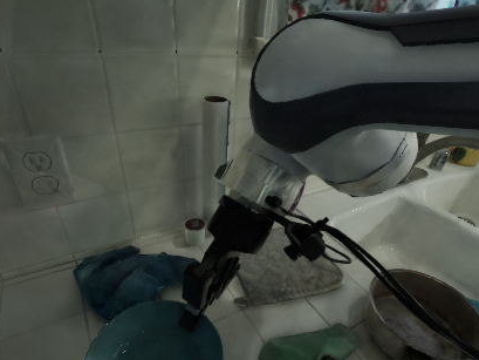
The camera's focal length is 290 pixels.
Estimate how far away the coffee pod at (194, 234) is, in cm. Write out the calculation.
Real span ~ 6.0 cm
Endpoints: (194, 216), (194, 246)
Apparent span = 246 - 216 = 30 px
Distance = focal length * real span / apparent span = 290 * 6.0 / 30 = 58.0 cm
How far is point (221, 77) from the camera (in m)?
0.511
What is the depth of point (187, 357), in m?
0.350
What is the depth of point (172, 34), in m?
0.437
